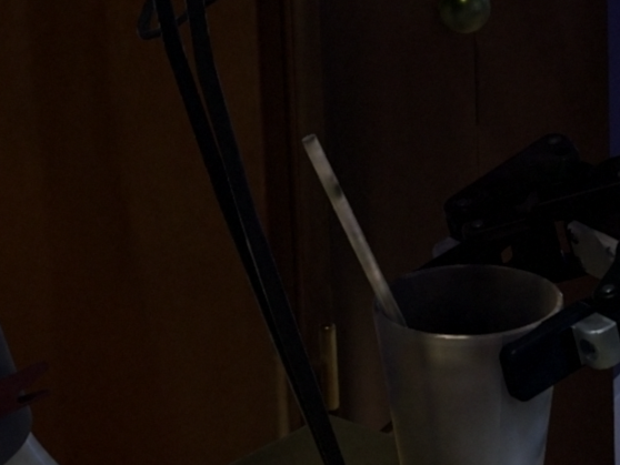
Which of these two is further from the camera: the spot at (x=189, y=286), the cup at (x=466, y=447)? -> spot at (x=189, y=286)
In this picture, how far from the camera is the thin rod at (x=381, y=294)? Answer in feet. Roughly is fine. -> 4
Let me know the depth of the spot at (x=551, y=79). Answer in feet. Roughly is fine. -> 7
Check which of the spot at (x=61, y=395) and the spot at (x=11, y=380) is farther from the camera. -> spot at (x=61, y=395)
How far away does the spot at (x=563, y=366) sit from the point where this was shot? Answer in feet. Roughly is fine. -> 4
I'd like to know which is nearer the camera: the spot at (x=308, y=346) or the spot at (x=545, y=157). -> spot at (x=545, y=157)
